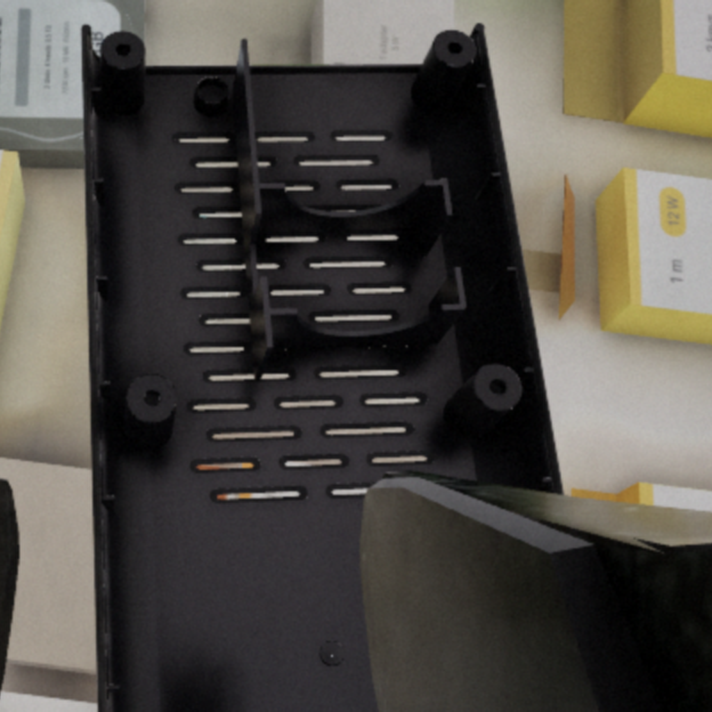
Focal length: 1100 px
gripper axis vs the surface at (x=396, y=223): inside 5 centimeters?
nope

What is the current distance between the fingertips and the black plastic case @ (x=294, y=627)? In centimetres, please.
10.2 centimeters

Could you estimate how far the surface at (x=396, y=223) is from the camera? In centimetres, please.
22.7 centimeters

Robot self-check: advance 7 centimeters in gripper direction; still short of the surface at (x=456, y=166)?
yep

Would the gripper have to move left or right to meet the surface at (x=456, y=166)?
right

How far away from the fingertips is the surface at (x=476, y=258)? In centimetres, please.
13.6 centimeters

